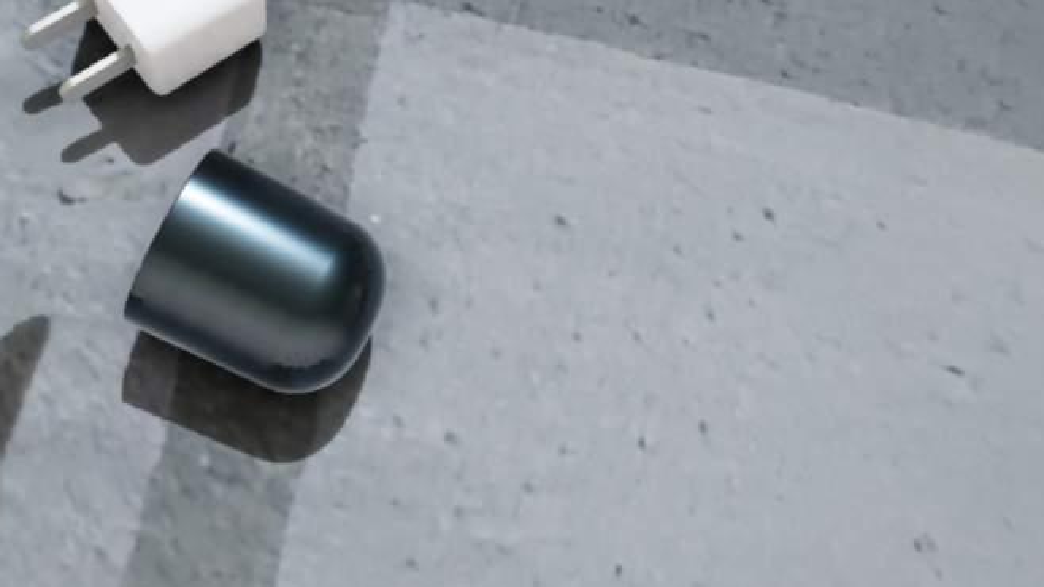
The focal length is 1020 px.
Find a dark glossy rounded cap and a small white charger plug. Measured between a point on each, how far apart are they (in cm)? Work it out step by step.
Dark glossy rounded cap: at (237, 300), depth ≈ 18.1 cm
Small white charger plug: at (151, 32), depth ≈ 19.1 cm
Gap in the image plane ≈ 5.4 cm
Depth gap = 19.1 - 18.1 = 1.0 cm
Distance = √(gap in the image plane² + depth gap²) = √(5.4² + 1.0²) = 5.5 cm
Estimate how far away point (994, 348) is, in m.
0.249
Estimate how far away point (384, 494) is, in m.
0.209
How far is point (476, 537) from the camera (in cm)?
21.1
